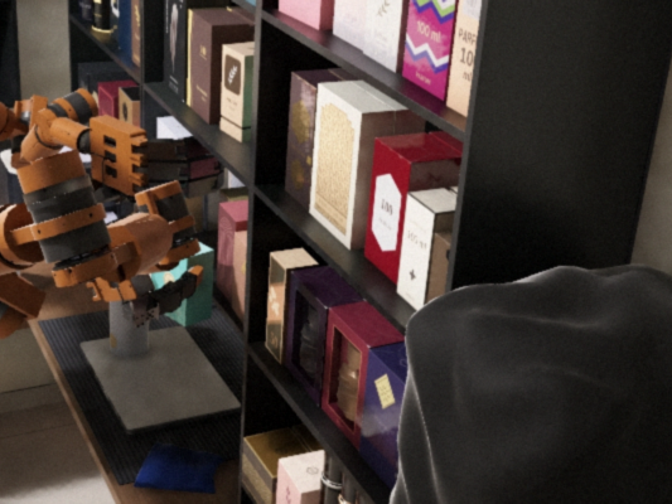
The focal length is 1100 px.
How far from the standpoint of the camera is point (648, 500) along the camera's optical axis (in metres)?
1.032

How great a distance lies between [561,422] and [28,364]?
2.776 metres

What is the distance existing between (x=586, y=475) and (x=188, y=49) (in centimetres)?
127.9

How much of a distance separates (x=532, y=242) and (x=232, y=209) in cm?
77.0

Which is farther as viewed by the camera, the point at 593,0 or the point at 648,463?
the point at 593,0

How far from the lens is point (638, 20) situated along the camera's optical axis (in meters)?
1.192

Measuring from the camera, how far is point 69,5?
8.545 ft

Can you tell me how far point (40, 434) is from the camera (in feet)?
11.235

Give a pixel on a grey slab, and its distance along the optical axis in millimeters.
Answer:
(183, 372), 2341 millimeters

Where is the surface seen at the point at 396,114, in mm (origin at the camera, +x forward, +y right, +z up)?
(1464, 80, 183)

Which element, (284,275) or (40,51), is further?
(40,51)

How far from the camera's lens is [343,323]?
61.67 inches

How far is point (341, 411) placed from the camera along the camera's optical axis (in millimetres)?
1634

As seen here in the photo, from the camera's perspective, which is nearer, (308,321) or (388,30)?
(388,30)

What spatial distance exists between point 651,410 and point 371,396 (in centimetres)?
55.8

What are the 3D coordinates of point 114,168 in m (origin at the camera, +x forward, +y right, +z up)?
(1.989, -0.400, 0.151)

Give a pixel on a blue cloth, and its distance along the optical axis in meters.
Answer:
(156, 473), 2.032 meters

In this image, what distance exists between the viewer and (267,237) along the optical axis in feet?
5.798

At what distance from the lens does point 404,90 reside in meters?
1.286
